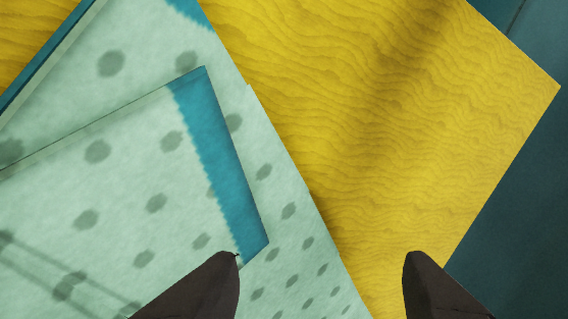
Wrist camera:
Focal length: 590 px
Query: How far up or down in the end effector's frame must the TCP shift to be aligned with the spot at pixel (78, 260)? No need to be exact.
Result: 0.03 m down
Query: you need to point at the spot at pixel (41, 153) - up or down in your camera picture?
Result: up
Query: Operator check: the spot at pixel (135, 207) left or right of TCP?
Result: left
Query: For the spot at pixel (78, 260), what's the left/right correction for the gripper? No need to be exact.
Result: 0.08 m to the left
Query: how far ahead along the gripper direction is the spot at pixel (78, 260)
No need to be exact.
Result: 0.05 m
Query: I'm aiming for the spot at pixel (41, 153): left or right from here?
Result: left
